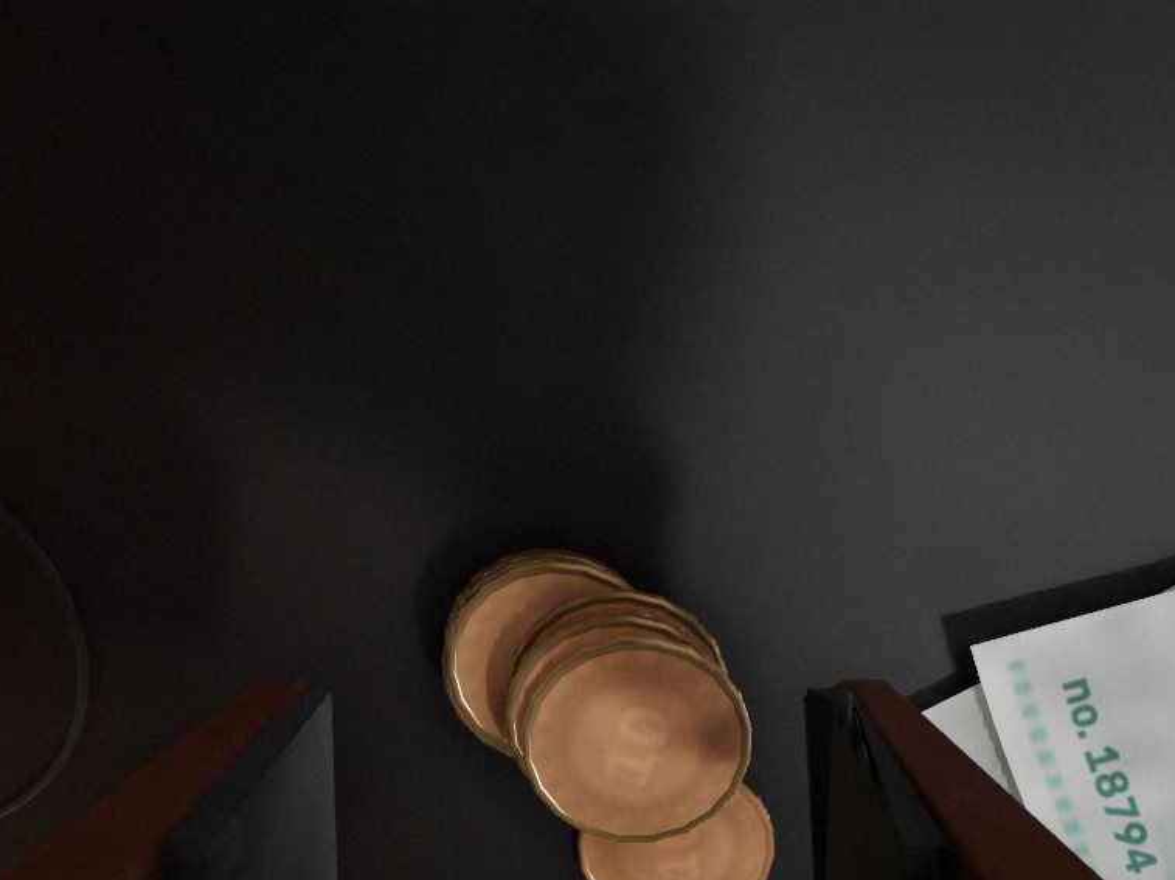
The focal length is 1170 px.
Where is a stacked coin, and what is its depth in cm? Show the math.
Pixel: (610, 716)
Edge pixels: (521, 739), (750, 739)
Apparent span = 750 - 521 = 229 px
True span ~ 2.6 cm
Distance = focal length * true span / apparent span = 1170 * 2.6 / 229 = 13.3 cm
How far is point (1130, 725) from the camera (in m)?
0.148
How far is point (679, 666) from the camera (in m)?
0.132
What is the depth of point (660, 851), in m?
0.158
